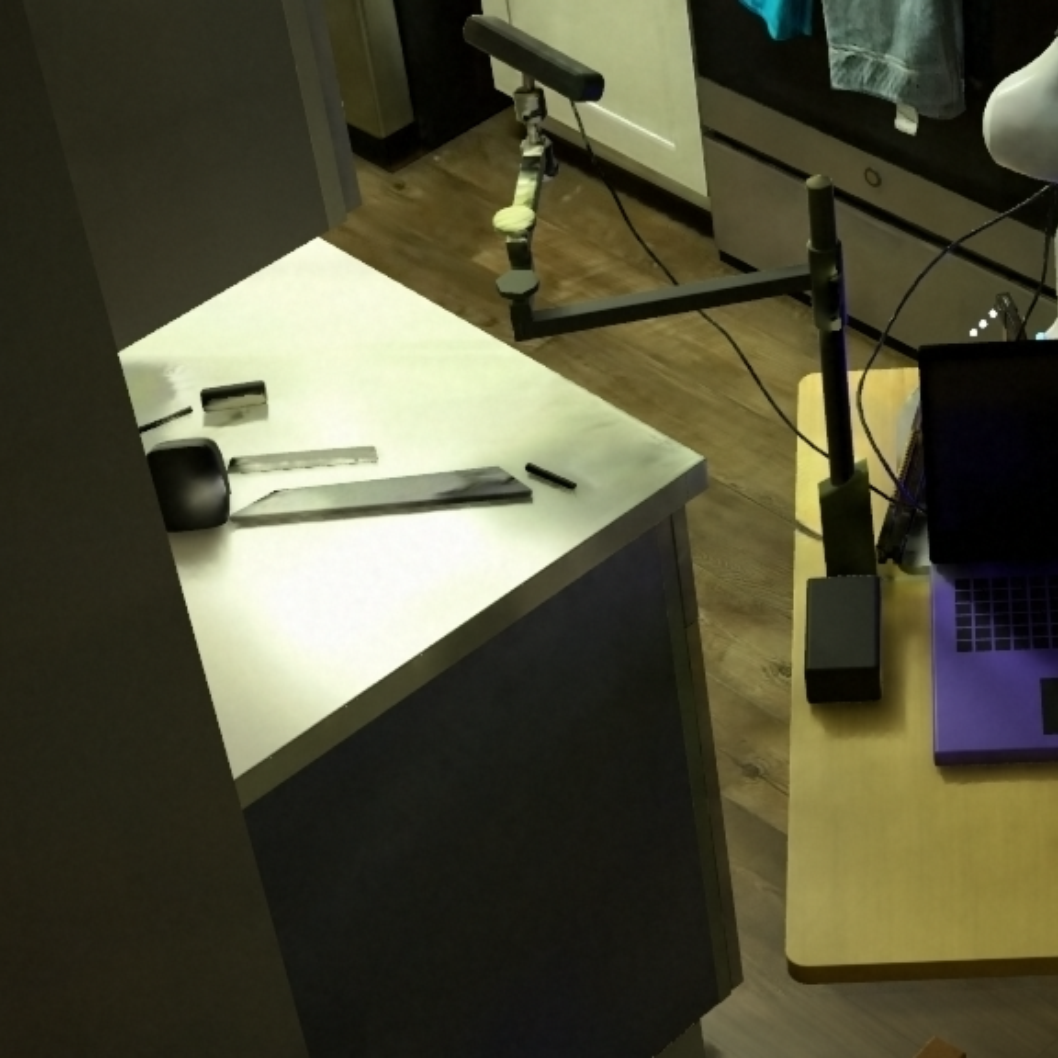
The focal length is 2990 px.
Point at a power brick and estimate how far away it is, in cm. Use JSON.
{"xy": [834, 601], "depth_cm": 302.1}
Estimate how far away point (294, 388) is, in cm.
316.4
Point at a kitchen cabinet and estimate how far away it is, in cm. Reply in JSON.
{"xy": [706, 742], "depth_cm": 326.8}
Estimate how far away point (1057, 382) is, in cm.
292.9
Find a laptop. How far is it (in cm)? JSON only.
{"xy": [1042, 450], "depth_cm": 298.6}
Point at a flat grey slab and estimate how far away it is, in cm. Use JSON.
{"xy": [379, 498], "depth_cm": 299.6}
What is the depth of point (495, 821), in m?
3.06
